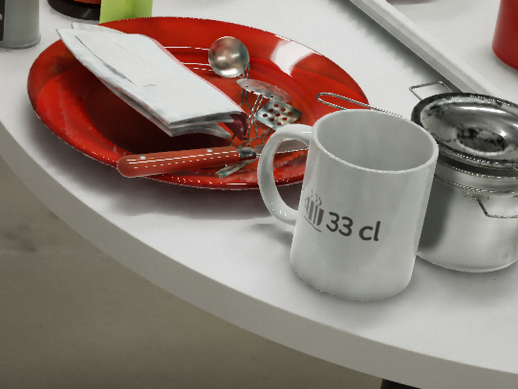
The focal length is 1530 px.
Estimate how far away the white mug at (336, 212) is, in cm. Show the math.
Actual span ≈ 12.1 cm
Opposite edges: (319, 290), (359, 109)
Apparent span = √((359 - 319)² + (290 - 109)²) = 185 px
Distance from the camera = focal length × actual span / apparent span = 1530 × 12.1 / 185 = 100.1 cm
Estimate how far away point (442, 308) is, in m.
0.991
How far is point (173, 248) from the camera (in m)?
1.005
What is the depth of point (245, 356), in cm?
211.0
